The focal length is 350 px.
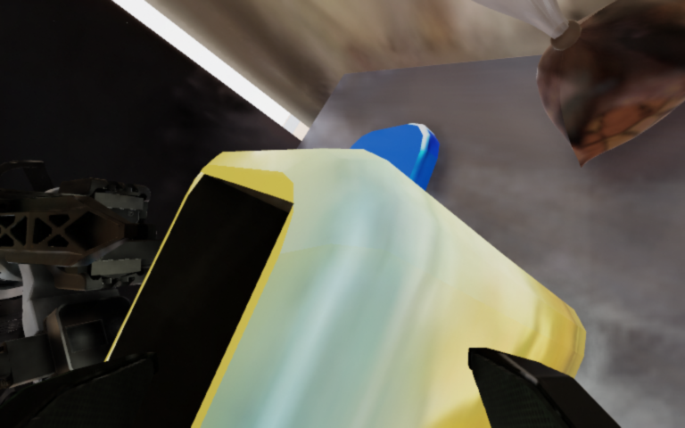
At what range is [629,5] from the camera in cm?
14.6

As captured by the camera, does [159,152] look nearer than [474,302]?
No

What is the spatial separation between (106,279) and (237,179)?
0.448ft

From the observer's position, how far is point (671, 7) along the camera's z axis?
5.38 inches

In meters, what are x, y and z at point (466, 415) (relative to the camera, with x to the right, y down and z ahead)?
(0.036, 0.058, 0.100)

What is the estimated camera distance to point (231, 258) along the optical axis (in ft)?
0.608

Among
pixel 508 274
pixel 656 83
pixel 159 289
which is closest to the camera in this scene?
pixel 508 274

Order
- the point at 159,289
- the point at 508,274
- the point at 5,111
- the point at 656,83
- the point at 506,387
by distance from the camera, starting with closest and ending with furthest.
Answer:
the point at 506,387
the point at 508,274
the point at 656,83
the point at 159,289
the point at 5,111

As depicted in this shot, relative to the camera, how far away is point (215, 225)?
7.01 inches

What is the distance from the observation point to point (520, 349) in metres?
0.111

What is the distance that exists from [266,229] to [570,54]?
16.5cm

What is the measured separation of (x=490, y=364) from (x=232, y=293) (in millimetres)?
145

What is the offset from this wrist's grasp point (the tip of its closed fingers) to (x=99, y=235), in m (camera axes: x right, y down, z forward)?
(-0.088, -0.031, 0.043)

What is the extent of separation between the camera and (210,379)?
0.190 m

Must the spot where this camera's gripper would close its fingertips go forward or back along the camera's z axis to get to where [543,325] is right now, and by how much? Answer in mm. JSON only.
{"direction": "forward", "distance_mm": 25}

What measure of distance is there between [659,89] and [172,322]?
0.240 metres

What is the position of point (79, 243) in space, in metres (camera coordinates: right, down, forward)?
(-0.102, 0.012, 0.134)

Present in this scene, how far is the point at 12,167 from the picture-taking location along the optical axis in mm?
225

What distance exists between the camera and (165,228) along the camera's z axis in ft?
1.566

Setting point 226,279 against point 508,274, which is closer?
point 508,274

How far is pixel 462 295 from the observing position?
0.284 ft

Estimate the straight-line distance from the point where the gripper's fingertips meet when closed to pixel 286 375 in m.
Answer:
0.030

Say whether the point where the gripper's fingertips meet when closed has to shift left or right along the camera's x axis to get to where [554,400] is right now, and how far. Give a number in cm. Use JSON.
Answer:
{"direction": "right", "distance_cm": 4.2}

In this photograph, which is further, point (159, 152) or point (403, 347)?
point (159, 152)

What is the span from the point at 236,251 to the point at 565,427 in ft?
0.532

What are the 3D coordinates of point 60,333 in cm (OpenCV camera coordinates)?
(-15.1, 6.4, 18.5)
